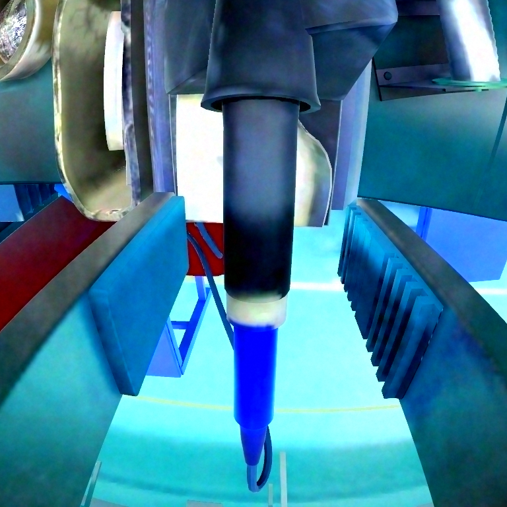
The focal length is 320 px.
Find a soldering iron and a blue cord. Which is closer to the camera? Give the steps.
Soldering iron: pixel (263, 263), depth ≈ 7.8 cm
Blue cord: pixel (195, 243), depth ≈ 25.7 cm
Depths: 7.8 < 25.7
Answer: soldering iron
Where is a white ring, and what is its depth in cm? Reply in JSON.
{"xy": [113, 77], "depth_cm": 12.0}
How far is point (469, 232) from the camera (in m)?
0.572
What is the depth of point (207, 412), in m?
1.702
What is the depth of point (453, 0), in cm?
11.5
